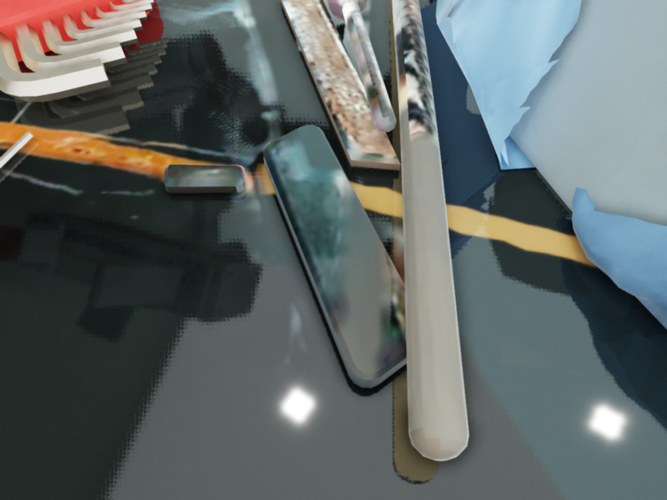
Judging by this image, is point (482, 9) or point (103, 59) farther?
point (103, 59)

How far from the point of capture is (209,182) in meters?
0.184

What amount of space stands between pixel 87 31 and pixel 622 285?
0.257 meters

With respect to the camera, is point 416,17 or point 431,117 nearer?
point 431,117

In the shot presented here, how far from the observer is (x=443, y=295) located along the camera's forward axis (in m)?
0.135

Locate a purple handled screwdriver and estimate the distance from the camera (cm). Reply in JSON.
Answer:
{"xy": [358, 29], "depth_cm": 22.8}

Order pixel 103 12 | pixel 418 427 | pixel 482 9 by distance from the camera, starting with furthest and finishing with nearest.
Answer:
pixel 103 12 → pixel 482 9 → pixel 418 427

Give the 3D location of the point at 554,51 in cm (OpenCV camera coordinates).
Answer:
(7.9, -7.1, 16.6)

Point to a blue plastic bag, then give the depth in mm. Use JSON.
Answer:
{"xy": [494, 51], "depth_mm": 154}

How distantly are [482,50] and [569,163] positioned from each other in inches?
2.34

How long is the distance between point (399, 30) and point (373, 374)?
0.571 ft

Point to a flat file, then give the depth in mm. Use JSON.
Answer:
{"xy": [351, 107], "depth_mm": 212}

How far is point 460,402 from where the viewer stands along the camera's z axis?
0.118 meters

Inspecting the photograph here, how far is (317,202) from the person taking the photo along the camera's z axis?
0.572ft

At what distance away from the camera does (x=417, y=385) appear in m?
0.121

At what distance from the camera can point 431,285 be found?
13.6cm

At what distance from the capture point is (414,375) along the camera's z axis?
0.406 ft

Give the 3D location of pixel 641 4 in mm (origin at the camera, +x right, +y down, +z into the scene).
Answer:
(92, -73, 140)

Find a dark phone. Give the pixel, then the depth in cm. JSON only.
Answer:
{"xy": [365, 343], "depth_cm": 14.2}

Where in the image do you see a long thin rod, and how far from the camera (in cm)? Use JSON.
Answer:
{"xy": [447, 414], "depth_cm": 11.4}

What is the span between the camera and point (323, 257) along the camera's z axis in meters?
0.160

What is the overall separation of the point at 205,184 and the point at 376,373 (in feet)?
0.330
